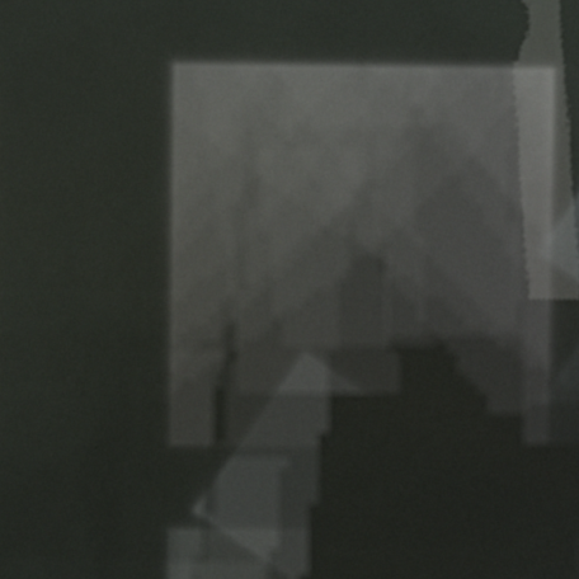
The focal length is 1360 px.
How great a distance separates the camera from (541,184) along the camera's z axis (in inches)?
3.03

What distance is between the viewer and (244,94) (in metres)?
0.075

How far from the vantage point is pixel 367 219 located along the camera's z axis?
76 millimetres

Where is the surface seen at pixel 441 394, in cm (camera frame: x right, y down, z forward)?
(0.8, 0.6, 7.8)

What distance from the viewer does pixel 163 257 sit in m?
0.076

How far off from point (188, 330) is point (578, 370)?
0.072 ft

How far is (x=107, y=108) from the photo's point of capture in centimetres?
7.4

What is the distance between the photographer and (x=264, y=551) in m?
0.078

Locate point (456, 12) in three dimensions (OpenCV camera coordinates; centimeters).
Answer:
(0.9, -1.5, 7.5)

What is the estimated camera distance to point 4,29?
73mm

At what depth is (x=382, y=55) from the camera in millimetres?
75

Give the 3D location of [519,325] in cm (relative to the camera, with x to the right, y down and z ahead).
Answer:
(1.3, 0.2, 7.8)

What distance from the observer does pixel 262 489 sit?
78 mm
